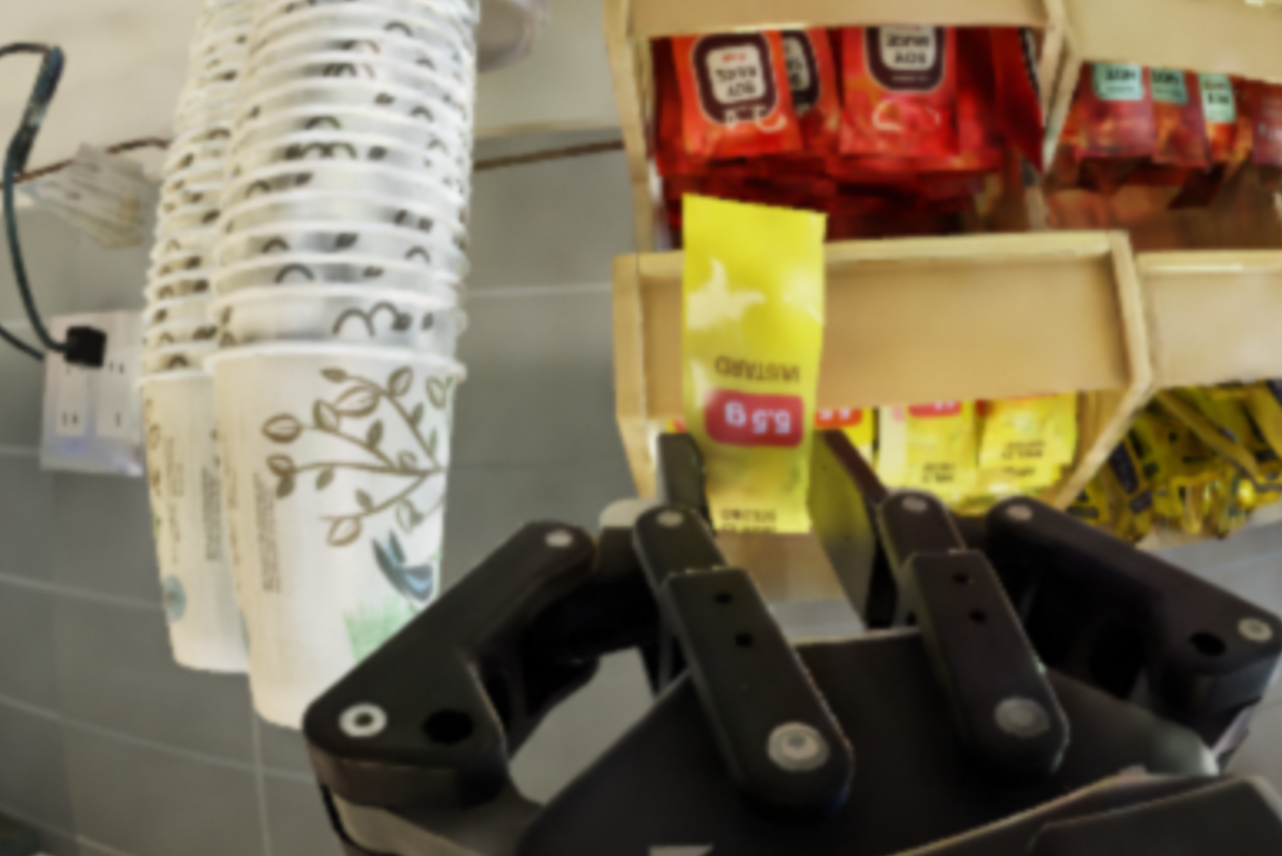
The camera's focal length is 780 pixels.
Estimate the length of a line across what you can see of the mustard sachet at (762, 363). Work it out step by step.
Physical span ≈ 3.0 cm
Edges: (683, 363), (818, 363)
Apparent span = 818 - 683 = 135 px
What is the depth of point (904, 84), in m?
0.257
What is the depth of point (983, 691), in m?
0.072
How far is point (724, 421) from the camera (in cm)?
16.4
